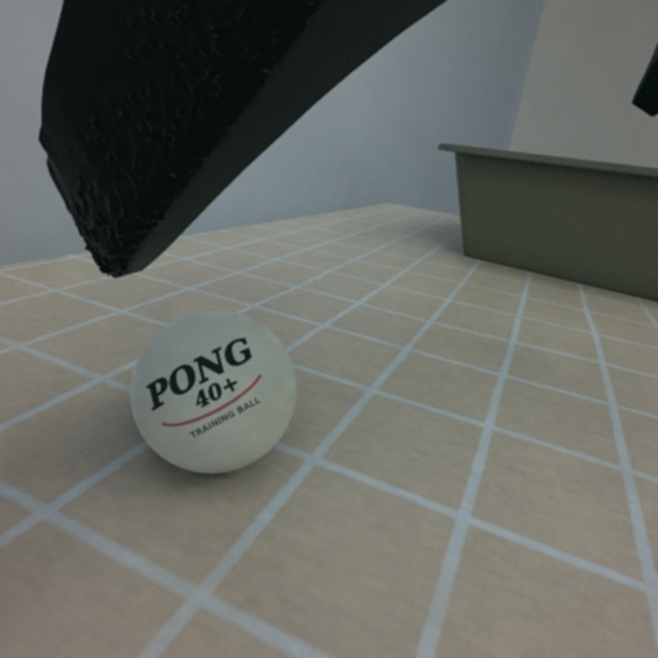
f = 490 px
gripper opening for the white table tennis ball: 4 centimetres
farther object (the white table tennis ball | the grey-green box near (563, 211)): The grey-green box
